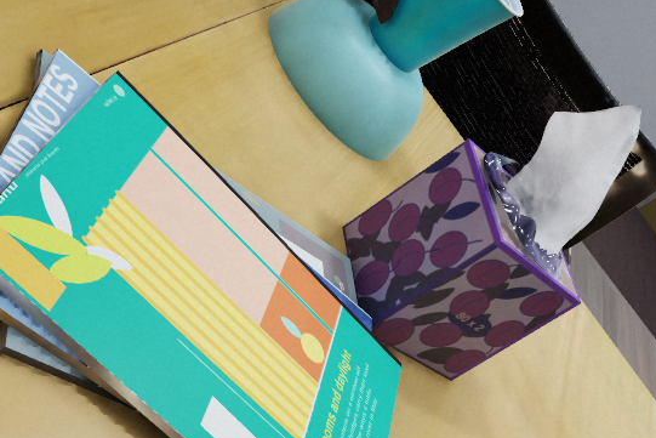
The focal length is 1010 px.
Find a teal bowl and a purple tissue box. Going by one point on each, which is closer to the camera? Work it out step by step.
Teal bowl: at (374, 87), depth ~ 88.9 cm
Purple tissue box: at (481, 273), depth ~ 72.8 cm
Depths: 72.8 < 88.9
Closer: purple tissue box
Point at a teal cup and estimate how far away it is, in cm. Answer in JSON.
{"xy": [429, 15], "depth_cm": 87.9}
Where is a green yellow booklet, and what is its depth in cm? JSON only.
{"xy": [234, 352], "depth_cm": 57.4}
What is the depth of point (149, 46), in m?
0.716
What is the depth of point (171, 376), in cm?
52.0
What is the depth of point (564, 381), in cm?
105.4
